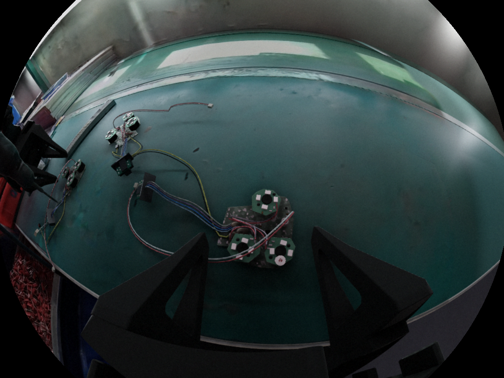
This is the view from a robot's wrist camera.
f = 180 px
distance gripper fingertips→the green circuit board located at <260, 217>?

2.4 centimetres

distance gripper fingertips→the aluminium heat sink bar located at <109, 105>?

35.2 centimetres

distance gripper fingertips→pixel <271, 227>?

2.1 centimetres

distance gripper fingertips→pixel <67, 194>?

26.7 centimetres

distance gripper fingertips→pixel <148, 178>?

10.3 centimetres

